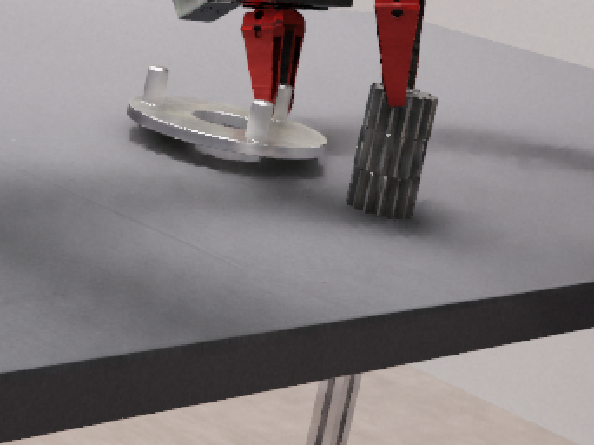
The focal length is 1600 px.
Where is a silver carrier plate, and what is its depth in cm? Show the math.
Position in the image: (290, 141)
Opposite edges: (128, 99), (302, 124)
Size in pixels = √((302 - 128)² + (124 - 99)²) = 176 px
True size ≈ 12.7 cm
Depth = focal length × true size / size in pixels = 1600 × 12.7 / 176 = 115.5 cm
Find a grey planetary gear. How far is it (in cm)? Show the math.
Position in the image: (379, 200)
Opposite edges: (349, 187), (414, 200)
Size in pixels = √((414 - 349)² + (200 - 187)²) = 66 px
True size ≈ 4.1 cm
Depth = focal length × true size / size in pixels = 1600 × 4.1 / 66 = 99.4 cm
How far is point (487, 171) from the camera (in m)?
1.201
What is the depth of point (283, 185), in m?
1.020
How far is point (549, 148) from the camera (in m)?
1.358
